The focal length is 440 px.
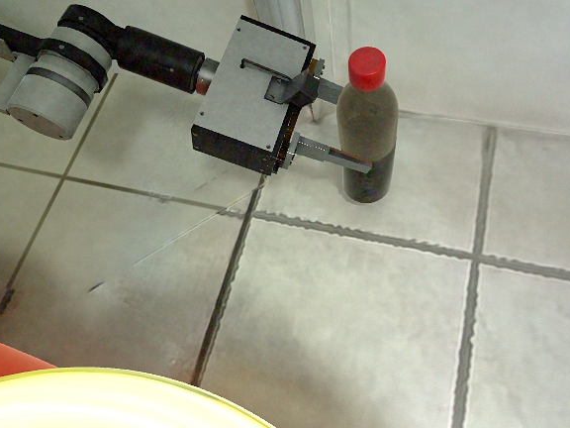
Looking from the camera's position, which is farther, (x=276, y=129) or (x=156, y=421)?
(x=276, y=129)

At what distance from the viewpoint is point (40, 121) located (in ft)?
1.345

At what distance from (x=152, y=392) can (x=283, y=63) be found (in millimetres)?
372

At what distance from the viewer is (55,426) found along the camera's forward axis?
16.8 cm

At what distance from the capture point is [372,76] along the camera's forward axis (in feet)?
1.162

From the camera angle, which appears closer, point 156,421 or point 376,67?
point 156,421

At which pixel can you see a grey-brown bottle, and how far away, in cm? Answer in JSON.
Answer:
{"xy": [365, 121], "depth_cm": 39.4}

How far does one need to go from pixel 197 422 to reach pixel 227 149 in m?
0.320

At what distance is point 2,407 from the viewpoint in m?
0.160

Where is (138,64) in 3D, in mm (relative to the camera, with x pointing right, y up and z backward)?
(-140, 144, -439)

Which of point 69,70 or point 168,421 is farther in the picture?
point 69,70

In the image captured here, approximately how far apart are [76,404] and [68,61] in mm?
351

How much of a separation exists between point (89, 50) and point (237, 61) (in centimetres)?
13.3

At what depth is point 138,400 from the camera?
0.144m

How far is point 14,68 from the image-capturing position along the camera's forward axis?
16.67 inches

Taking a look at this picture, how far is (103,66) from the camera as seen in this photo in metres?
0.437

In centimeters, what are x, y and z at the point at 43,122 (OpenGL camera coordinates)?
(-21.3, 8.1, -41.0)

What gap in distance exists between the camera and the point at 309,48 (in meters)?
0.459
